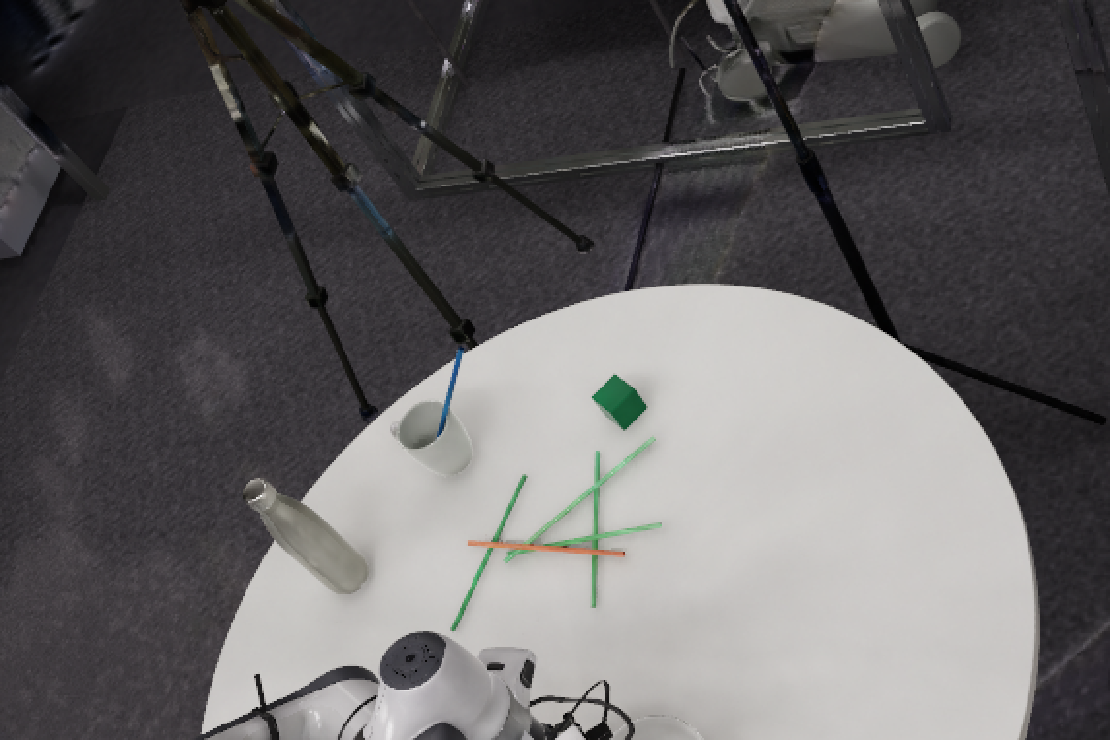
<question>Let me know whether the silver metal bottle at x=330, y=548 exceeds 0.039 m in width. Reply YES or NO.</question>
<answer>YES</answer>
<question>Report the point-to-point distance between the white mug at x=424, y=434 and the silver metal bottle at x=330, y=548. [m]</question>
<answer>0.24 m</answer>
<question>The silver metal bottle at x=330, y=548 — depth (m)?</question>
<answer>2.24 m</answer>
